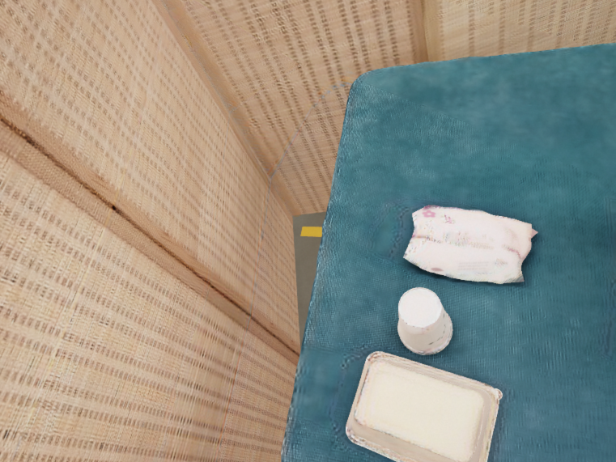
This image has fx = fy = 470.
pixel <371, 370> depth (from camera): 593 mm.
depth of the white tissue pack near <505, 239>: 645 mm.
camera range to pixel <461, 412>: 542 mm.
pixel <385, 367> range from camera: 590 mm.
